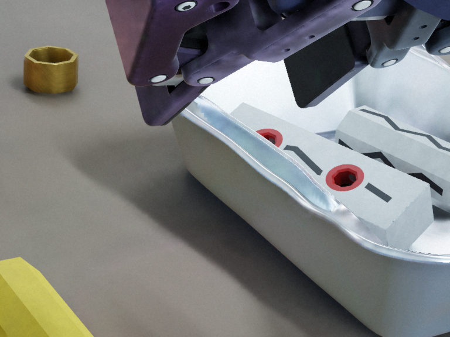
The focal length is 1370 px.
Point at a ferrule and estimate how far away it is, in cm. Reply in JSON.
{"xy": [62, 69], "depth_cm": 69.4}
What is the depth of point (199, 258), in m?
0.555
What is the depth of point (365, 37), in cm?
41.4
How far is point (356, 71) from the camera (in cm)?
42.5
